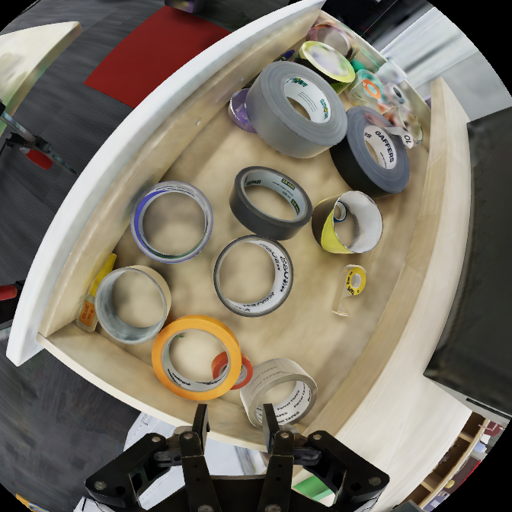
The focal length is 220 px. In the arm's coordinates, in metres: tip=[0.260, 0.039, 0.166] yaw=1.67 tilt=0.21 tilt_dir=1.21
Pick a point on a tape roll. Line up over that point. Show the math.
Tape roll: pixel (138, 206)
Going straight down, the gripper lands at: (215, 348)
Offset right in the picture ≈ -0.084 m
Offset up in the picture ≈ 0.170 m
Picture right, in the arm's axes = (cos(yaw), sin(yaw)) = (cos(1.67), sin(1.67)) = (-0.099, 0.995)
Picture up, in the arm's axes = (-sin(yaw), cos(yaw)) = (-0.995, -0.099)
Move = offset right × picture right + offset up × picture up = -0.084 × (-0.099, 0.995) + 0.170 × (-0.995, -0.099) = (-0.161, -0.100) m
Goal = tip + move = (0.260, 0.039) + (-0.161, -0.100) = (0.099, -0.061) m
Distance to move = √((-0.161)² + (-0.100)²) = 0.190 m
Lined up before moving (within 0.02 m)? 0.190 ≥ 0.02, so no
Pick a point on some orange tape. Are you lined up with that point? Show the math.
Orange tape: pixel (168, 370)
Going straight down, the gripper lands at: (215, 348)
Offset right in the picture ≈ -0.060 m
Offset up in the picture ≈ -0.017 m
Picture right, in the arm's axes = (cos(yaw), sin(yaw)) = (cos(1.67), sin(1.67)) = (-0.099, 0.995)
Picture up, in the arm's axes = (-sin(yaw), cos(yaw)) = (-0.995, -0.099)
Move = offset right × picture right + offset up × picture up = -0.060 × (-0.099, 0.995) + (-0.017) × (-0.995, -0.099) = (0.023, -0.058) m
Goal = tip + move = (0.260, 0.039) + (0.023, -0.058) = (0.283, -0.019) m
Distance to move = √(0.023² + (-0.058)²) = 0.062 m
Lined up (within 0.02 m)? 0.062 ≥ 0.02, so no
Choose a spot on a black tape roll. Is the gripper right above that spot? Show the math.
Black tape roll: pixel (284, 286)
Going straight down, the gripper lands at: (215, 348)
Offset right in the picture ≈ 0.074 m
Offset up in the picture ≈ 0.086 m
Picture right, in the arm's axes = (cos(yaw), sin(yaw)) = (cos(1.67), sin(1.67)) = (-0.099, 0.995)
Picture up, in the arm's axes = (-sin(yaw), cos(yaw)) = (-0.995, -0.099)
Move = offset right × picture right + offset up × picture up = 0.074 × (-0.099, 0.995) + 0.086 × (-0.995, -0.099) = (-0.093, 0.065) m
Goal = tip + move = (0.260, 0.039) + (-0.093, 0.065) = (0.167, 0.104) m
Distance to move = √((-0.093)² + 0.065²) = 0.113 m
Lined up (within 0.02 m)? 0.113 ≥ 0.02, so no
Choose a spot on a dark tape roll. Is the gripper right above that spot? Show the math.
Dark tape roll: pixel (373, 174)
Going straight down, the gripper lands at: (215, 348)
Offset right in the picture ≈ 0.221 m
Offset up in the picture ≈ 0.239 m
Picture right, in the arm's axes = (cos(yaw), sin(yaw)) = (cos(1.67), sin(1.67)) = (-0.099, 0.995)
Picture up, in the arm's axes = (-sin(yaw), cos(yaw)) = (-0.995, -0.099)
Move = offset right × picture right + offset up × picture up = 0.221 × (-0.099, 0.995) + 0.239 × (-0.995, -0.099) = (-0.260, 0.196) m
Goal = tip + move = (0.260, 0.039) + (-0.260, 0.196) = (0.000, 0.235) m
Distance to move = √((-0.260)² + 0.196²) = 0.326 m
Lined up (within 0.02 m)? 0.326 ≥ 0.02, so no
